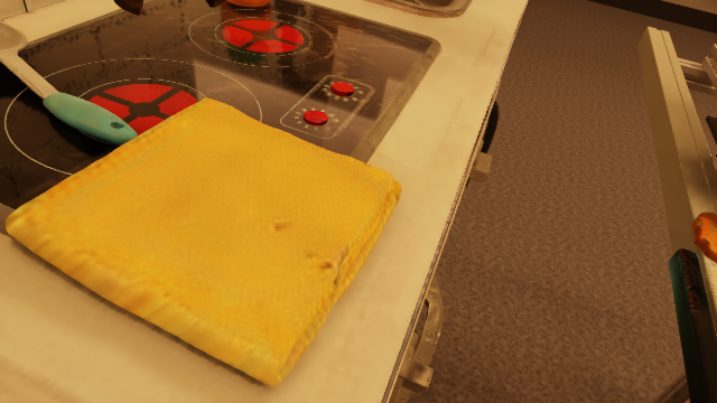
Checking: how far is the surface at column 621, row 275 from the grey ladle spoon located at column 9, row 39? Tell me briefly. I get 123.6 cm.
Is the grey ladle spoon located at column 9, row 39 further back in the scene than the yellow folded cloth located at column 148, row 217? Yep.
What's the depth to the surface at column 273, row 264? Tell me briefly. The surface at column 273, row 264 sits about 15.5 cm away.
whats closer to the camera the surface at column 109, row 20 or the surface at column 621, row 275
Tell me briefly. The nearer one is the surface at column 109, row 20.
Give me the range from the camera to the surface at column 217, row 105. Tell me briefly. It's about 22.1 cm away.
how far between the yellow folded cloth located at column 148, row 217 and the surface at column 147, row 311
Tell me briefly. My estimate is 3.5 cm.
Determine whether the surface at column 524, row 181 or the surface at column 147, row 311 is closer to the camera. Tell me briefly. The surface at column 147, row 311, by the look of it.
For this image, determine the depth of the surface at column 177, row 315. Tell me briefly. Close to 13.8 cm.
